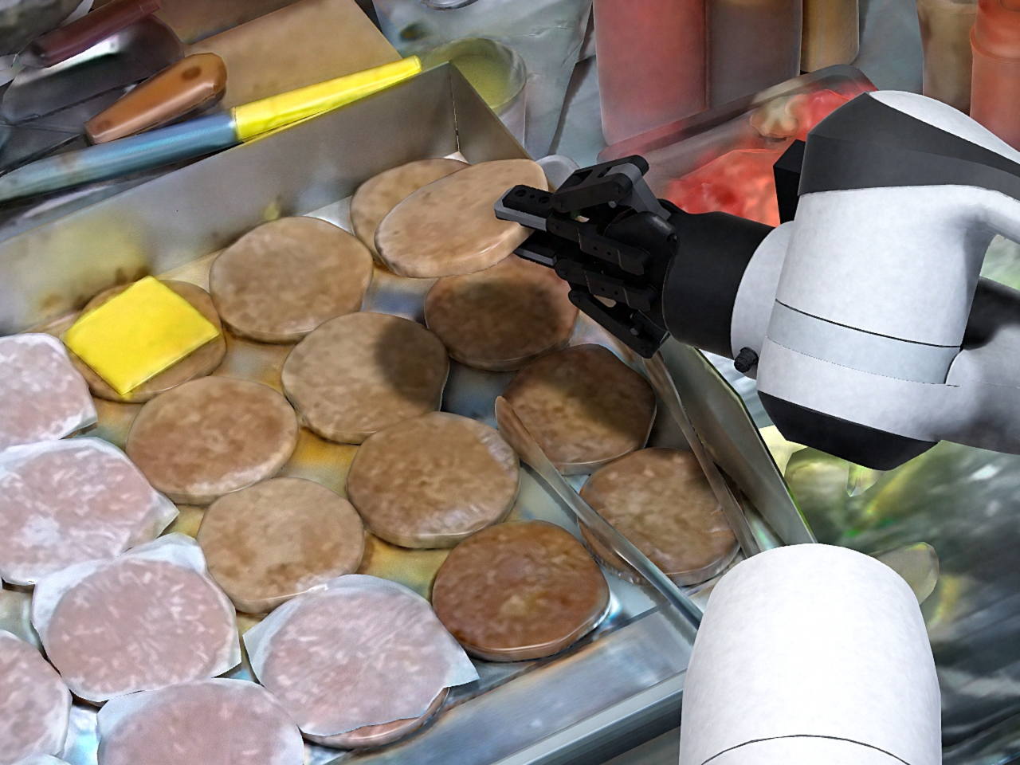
Find the real distance, not the image one, between the patty near (467, 232) and the paper-covered raw patty near (347, 647). I need it in metres.
Answer: Close to 0.25 m.
Depth estimate for the cooked patty near (196, 460), please. I need it in metres.
Answer: Maybe 1.95 m.
Edge to edge, how wide is the cooked patty near (196, 460)? I need it in metres.
Answer: That'd be about 0.10 m.
The paper-covered raw patty near (347, 647) width? I need it in metres.
Answer: The paper-covered raw patty near (347, 647): about 0.11 m.
How far is the paper-covered raw patty near (347, 647) from me, looking through this camera? I need it in metres.
Answer: It's about 1.84 m away.
